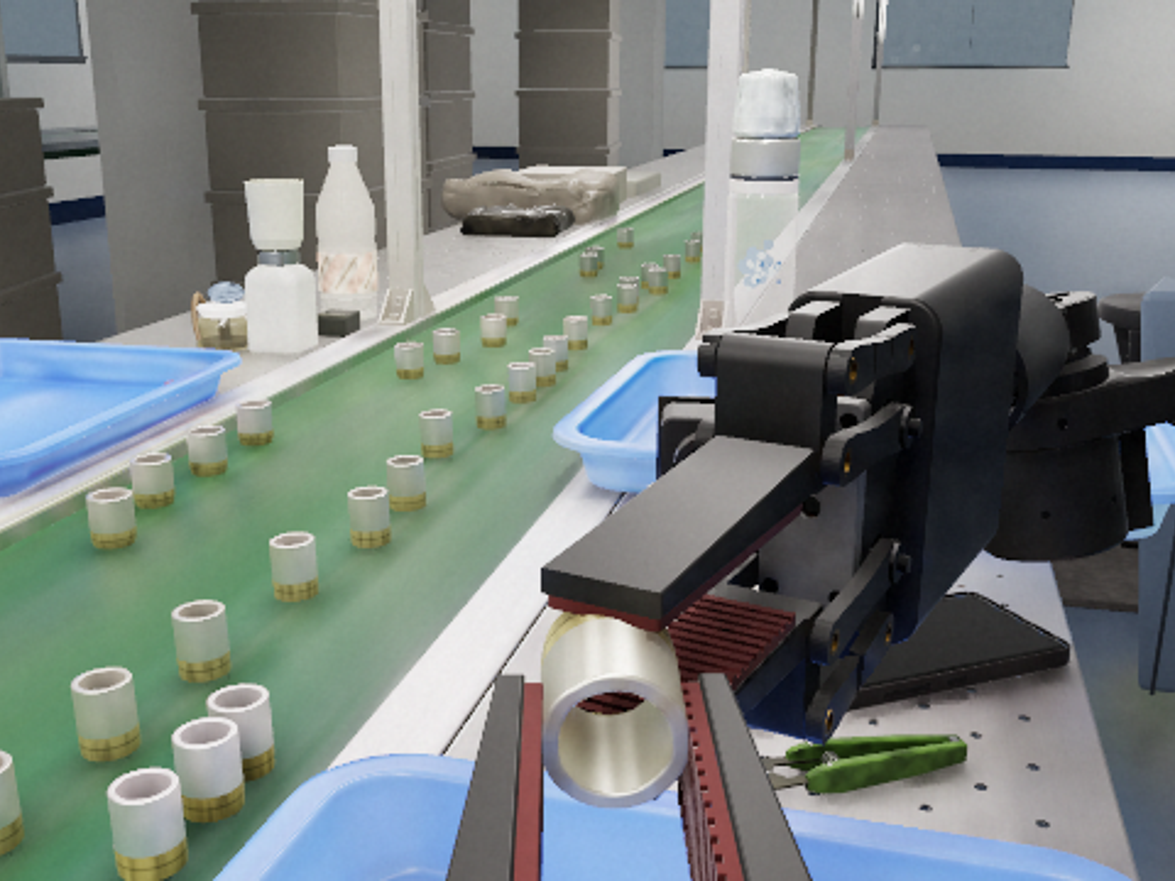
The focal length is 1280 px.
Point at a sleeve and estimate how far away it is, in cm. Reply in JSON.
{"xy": [657, 759], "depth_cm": 20.1}
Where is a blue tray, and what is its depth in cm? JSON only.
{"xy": [62, 407], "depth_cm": 101.2}
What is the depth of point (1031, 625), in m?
0.589
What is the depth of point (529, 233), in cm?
208.1
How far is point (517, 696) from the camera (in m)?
0.201
